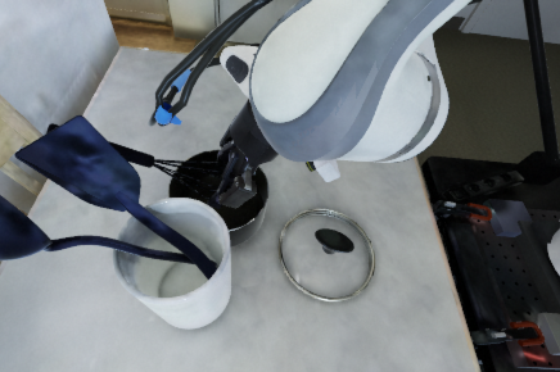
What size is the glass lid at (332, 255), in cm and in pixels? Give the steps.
Physical span ≈ 17.0 cm
Edge pixels: (278, 255), (375, 255)
Span in pixels = 375 - 278 = 97 px
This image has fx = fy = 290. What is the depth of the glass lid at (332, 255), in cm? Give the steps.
Depth = focal length * physical span / span in pixels = 290 * 17.0 / 97 = 50.8 cm
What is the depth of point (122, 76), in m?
0.711
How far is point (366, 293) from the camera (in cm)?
47.9
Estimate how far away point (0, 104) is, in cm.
48.2
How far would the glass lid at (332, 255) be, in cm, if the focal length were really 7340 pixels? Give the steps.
Depth = focal length * physical span / span in pixels = 7340 * 17.0 / 97 = 1286.4 cm
